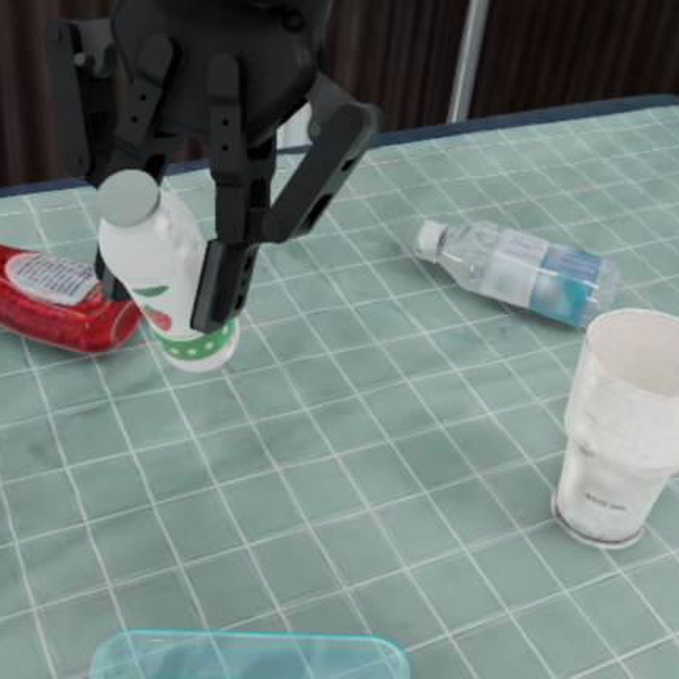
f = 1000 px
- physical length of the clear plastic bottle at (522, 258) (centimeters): 14
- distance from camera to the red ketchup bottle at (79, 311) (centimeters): 65
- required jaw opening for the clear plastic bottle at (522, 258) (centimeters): 5
